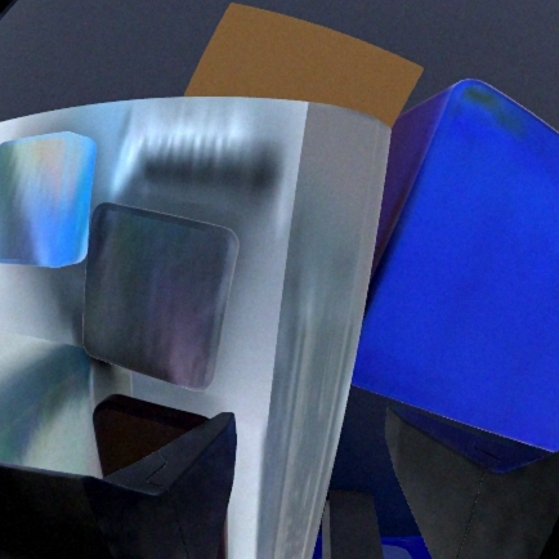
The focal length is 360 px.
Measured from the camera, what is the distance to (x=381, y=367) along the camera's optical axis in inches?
16.40

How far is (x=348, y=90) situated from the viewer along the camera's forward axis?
527 mm

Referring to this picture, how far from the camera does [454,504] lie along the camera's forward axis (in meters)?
0.059

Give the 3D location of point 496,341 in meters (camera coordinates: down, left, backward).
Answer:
(0.072, -0.273, -0.396)

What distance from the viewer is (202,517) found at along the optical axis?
64mm

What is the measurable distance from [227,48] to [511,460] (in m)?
0.661

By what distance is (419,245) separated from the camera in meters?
0.392

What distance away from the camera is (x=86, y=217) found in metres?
0.173

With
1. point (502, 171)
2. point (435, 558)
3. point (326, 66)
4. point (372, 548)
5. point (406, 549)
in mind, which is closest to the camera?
point (435, 558)

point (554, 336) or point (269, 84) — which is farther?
point (269, 84)

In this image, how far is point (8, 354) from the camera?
163mm

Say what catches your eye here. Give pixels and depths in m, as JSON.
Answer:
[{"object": "small blue box", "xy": [41, 233], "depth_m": 0.156}, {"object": "dark case", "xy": [134, 263], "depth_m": 0.168}]

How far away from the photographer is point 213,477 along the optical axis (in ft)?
0.241

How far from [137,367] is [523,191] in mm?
444

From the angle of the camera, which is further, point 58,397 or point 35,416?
point 58,397

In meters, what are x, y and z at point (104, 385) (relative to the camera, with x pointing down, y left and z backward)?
(0.059, 0.104, -0.191)

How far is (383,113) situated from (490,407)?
0.468 metres

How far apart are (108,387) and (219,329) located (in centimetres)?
8.4
